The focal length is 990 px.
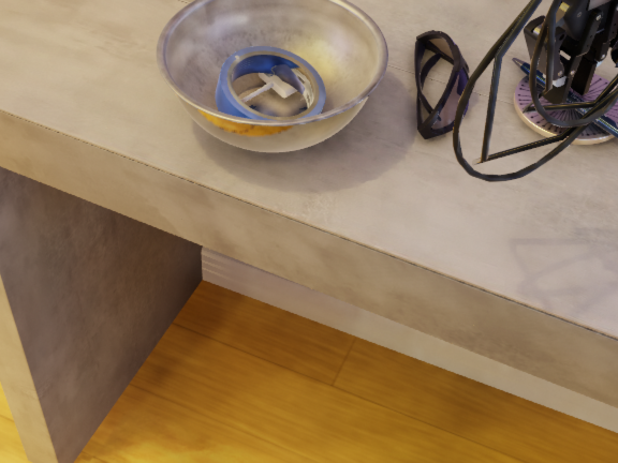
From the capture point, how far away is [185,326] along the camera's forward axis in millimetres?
1671

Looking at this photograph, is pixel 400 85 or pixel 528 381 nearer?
pixel 400 85

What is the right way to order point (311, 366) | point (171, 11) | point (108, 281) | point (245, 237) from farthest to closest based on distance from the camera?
point (311, 366) → point (108, 281) → point (171, 11) → point (245, 237)

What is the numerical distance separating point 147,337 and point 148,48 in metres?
0.73

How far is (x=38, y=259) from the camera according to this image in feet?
3.89

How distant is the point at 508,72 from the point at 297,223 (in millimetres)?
284

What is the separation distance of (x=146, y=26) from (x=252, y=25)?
12.5 cm

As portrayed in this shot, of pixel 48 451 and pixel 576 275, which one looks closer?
pixel 576 275

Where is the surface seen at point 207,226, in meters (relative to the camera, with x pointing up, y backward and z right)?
(0.004, -0.882, -0.091)

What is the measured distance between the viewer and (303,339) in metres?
1.66

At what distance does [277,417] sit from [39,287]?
50.2 centimetres

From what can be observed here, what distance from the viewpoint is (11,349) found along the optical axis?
1.24 meters

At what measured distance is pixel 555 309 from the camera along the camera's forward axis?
76.4 cm

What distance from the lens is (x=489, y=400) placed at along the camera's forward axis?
1597 millimetres

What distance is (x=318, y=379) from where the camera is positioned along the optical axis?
1.61 meters

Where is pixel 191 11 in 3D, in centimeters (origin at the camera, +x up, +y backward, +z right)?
(19.7, -88.2, -10.5)

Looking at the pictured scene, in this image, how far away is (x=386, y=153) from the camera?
87.4 cm
